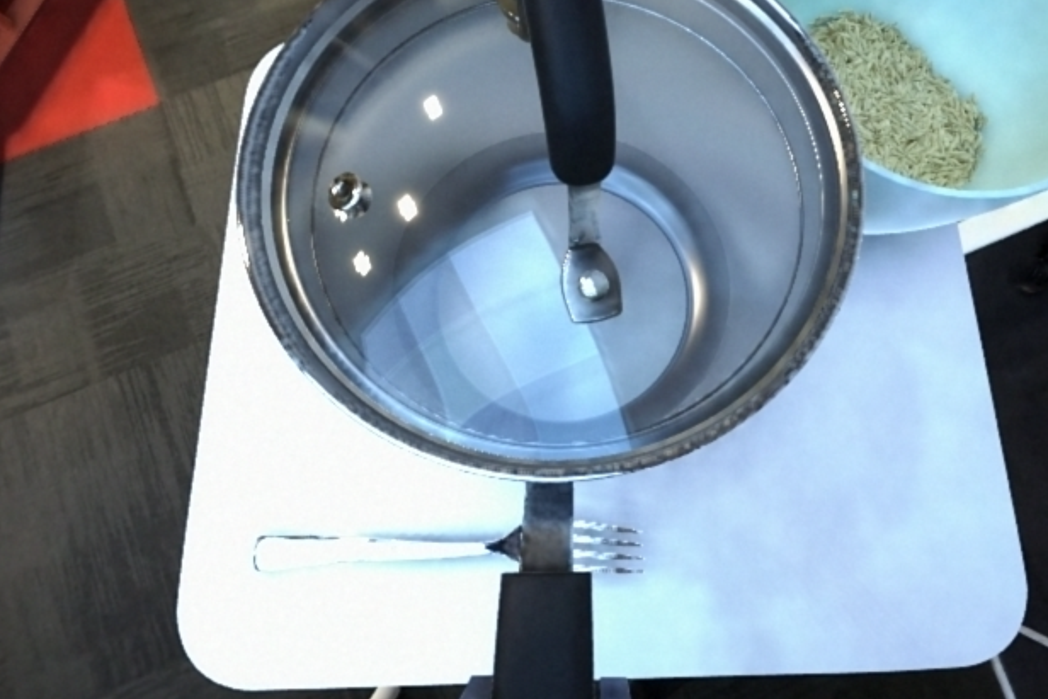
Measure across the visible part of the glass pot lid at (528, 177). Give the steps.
Real span ≈ 16.6 cm
Edge pixels: (345, 12), (763, 389)
Span in pixels = √((763 − 345)² + (389 − 12)²) = 563 px
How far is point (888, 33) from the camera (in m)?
0.199
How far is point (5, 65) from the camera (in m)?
0.933
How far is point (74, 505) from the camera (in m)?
0.795
